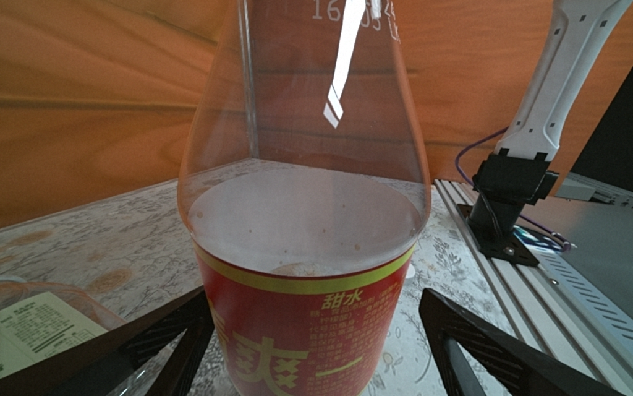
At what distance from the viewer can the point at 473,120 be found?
1.844 feet

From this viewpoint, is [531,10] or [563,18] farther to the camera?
[531,10]

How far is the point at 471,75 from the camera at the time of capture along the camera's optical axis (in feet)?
1.736

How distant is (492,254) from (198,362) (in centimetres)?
38.3

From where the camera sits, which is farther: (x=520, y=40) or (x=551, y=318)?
(x=520, y=40)

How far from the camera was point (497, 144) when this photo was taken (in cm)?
29.7

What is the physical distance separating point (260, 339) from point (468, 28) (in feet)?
2.534

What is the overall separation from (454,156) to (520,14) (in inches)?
13.66

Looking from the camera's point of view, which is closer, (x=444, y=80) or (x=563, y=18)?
(x=563, y=18)

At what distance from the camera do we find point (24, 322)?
0.121 meters

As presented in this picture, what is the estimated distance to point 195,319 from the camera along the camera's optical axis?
0.229ft

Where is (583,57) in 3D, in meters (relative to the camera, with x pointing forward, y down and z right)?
(0.219, -0.160, 0.305)

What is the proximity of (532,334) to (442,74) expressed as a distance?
0.623m

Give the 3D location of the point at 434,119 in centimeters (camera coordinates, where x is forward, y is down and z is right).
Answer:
(59.5, -24.4, 36.5)

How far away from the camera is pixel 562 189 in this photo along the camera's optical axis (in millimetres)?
686

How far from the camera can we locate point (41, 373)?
37 mm

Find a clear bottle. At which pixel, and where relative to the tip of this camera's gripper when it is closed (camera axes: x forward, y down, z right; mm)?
(294,180), offset (-57, -47, -5)

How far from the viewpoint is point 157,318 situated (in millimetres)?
56
